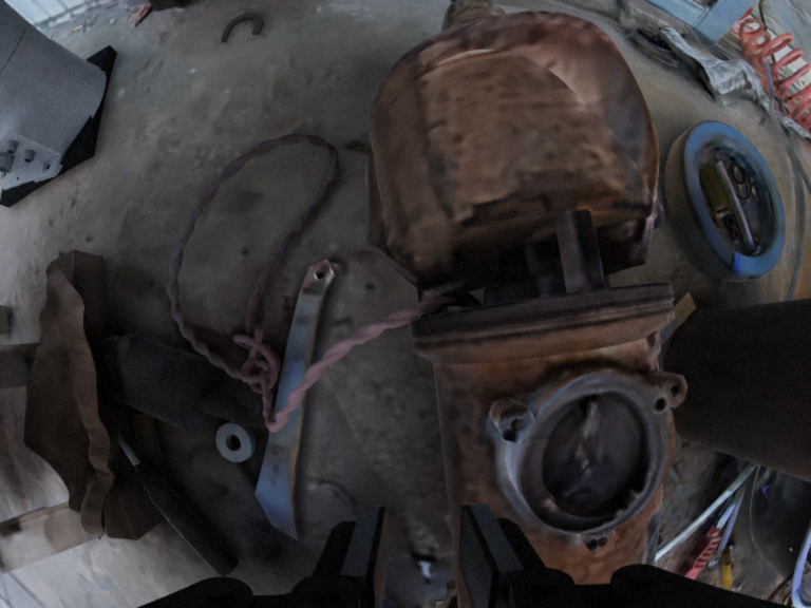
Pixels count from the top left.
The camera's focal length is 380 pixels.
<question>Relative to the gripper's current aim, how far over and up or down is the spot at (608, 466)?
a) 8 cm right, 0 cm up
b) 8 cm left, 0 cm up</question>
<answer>a)</answer>
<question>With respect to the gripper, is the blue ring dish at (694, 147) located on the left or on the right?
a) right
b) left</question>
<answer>a)</answer>
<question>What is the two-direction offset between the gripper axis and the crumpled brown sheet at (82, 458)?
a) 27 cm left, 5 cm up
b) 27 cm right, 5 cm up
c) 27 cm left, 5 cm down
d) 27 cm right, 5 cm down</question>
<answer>c)</answer>
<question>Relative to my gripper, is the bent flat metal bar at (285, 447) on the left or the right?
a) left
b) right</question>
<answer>a)</answer>
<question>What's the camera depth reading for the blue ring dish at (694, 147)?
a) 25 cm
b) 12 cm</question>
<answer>a)</answer>
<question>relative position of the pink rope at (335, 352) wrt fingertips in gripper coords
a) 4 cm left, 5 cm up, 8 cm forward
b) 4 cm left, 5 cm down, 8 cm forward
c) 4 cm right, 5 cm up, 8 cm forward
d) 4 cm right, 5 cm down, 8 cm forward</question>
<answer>a)</answer>
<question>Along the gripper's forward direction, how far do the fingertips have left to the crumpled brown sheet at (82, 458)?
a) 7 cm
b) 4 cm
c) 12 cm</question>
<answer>c)</answer>
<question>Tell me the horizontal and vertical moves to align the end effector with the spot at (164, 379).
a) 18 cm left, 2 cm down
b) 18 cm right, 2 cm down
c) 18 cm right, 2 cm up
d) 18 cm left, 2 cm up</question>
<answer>d)</answer>
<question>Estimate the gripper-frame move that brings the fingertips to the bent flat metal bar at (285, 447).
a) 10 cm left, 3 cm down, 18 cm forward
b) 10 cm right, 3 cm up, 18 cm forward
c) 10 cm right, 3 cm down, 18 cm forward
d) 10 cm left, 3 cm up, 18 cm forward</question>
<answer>a)</answer>
